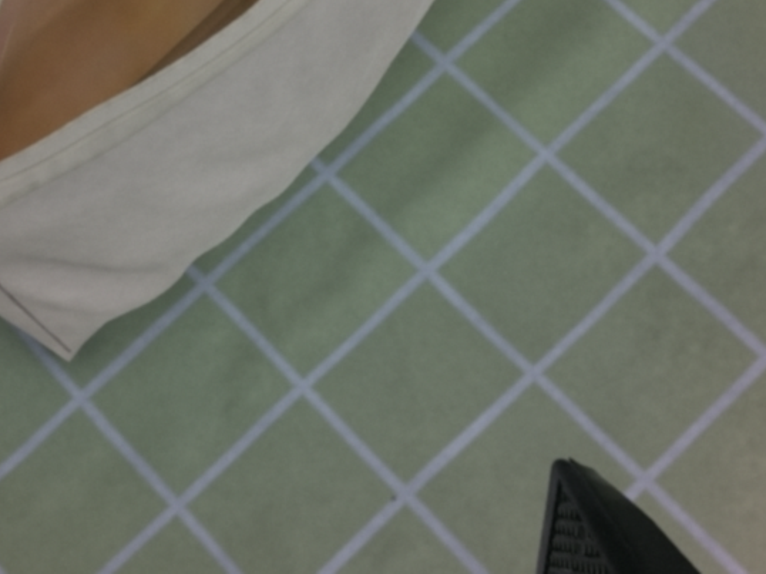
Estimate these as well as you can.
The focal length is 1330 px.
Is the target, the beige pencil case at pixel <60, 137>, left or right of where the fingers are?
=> For the beige pencil case, it's left.
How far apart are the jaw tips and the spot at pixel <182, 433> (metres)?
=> Around 0.221 metres to the spot at pixel <182, 433>.
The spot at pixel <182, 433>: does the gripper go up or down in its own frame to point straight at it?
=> In the end effector's frame, the vertical direction toward the spot at pixel <182, 433> is down.
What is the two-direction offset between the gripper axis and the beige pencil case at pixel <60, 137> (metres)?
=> Move 0.030 metres to the left and 0.025 metres down.
